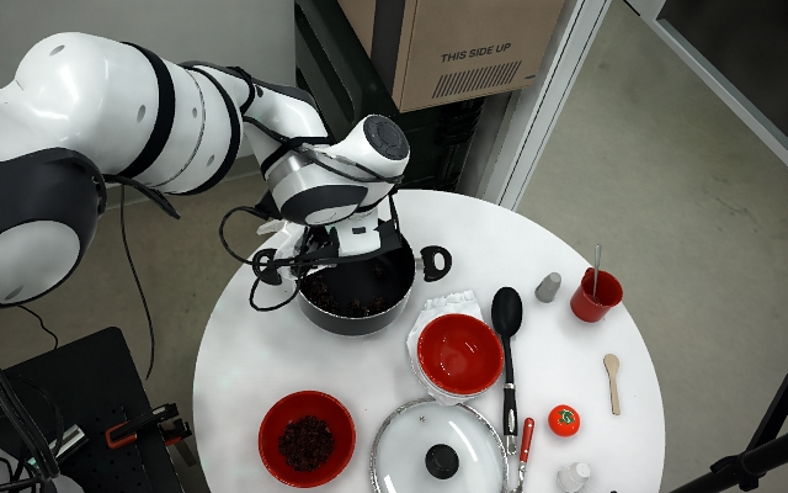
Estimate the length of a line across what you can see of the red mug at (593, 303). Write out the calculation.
Real size ≈ 11.3 cm
Edge pixels: (584, 321), (609, 273)
Size in pixels = √((609 - 584)² + (321 - 273)²) = 54 px
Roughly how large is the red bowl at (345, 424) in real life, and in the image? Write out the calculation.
Real size ≈ 16.3 cm
Edge pixels: (258, 439), (355, 439)
Size in pixels = 355 - 258 = 97 px
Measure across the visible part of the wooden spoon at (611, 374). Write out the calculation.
Real size ≈ 12.3 cm
Edge pixels: (611, 353), (612, 412)
Size in pixels = √((612 - 611)² + (412 - 353)²) = 59 px
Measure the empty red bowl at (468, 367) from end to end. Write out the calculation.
Real size ≈ 16.3 cm
Edge pixels: (429, 323), (491, 385)
Size in pixels = √((491 - 429)² + (385 - 323)²) = 88 px
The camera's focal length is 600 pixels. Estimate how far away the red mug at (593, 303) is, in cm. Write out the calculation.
Distance from the camera = focal length × real size / size in pixels = 600 × 11.3 / 54 = 125.6 cm
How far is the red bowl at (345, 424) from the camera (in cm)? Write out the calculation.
Distance from the camera = focal length × real size / size in pixels = 600 × 16.3 / 97 = 100.8 cm
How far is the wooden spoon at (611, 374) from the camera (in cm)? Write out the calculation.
Distance from the camera = focal length × real size / size in pixels = 600 × 12.3 / 59 = 125.1 cm
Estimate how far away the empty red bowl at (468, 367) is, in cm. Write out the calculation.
Distance from the camera = focal length × real size / size in pixels = 600 × 16.3 / 88 = 111.1 cm
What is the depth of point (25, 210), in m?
0.359
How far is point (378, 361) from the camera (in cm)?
116.3
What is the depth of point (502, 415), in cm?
111.6
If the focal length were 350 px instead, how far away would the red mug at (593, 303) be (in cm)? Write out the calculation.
Distance from the camera = focal length × real size / size in pixels = 350 × 11.3 / 54 = 73.2 cm
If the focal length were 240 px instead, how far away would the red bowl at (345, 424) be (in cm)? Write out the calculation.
Distance from the camera = focal length × real size / size in pixels = 240 × 16.3 / 97 = 40.3 cm
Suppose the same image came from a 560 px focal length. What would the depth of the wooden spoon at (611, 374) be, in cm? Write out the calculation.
Distance from the camera = focal length × real size / size in pixels = 560 × 12.3 / 59 = 116.7 cm
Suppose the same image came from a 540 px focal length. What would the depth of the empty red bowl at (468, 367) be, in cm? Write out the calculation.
Distance from the camera = focal length × real size / size in pixels = 540 × 16.3 / 88 = 100.0 cm
